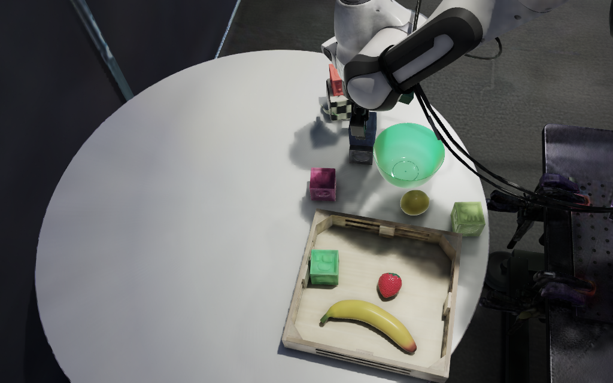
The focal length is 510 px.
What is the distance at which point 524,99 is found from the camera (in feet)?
7.156

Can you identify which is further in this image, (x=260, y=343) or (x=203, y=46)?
(x=203, y=46)

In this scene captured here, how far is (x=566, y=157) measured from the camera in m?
1.108

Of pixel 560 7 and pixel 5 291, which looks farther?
pixel 560 7

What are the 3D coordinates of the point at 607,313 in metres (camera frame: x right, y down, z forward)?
(0.542, 0.219, 0.918)

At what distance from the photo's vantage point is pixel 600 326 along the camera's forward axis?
919mm

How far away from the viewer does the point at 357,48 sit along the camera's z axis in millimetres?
859

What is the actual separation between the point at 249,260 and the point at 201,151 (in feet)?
1.047

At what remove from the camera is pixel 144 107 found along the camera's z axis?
4.358 feet

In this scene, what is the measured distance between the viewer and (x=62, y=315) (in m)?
1.046

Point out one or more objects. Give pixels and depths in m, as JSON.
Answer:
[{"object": "yellow lemon", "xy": [412, 199], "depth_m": 1.065}, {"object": "yellow banana", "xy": [376, 316], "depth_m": 0.954}, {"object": "red strawberry", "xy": [387, 289], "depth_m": 0.983}, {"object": "light green block", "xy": [470, 216], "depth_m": 1.033}, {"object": "green bowl", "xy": [418, 152], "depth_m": 1.167}, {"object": "pink block", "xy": [322, 187], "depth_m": 1.098}]

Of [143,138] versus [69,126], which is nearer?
[143,138]

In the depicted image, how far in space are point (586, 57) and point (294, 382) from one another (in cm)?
207.0

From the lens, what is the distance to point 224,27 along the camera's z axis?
249.5 centimetres

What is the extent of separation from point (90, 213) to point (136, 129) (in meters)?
0.248

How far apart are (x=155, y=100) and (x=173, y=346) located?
0.654 m

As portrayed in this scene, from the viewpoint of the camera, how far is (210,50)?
7.734 ft

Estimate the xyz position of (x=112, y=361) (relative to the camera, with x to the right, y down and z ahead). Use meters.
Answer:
(-0.377, 0.329, 0.989)
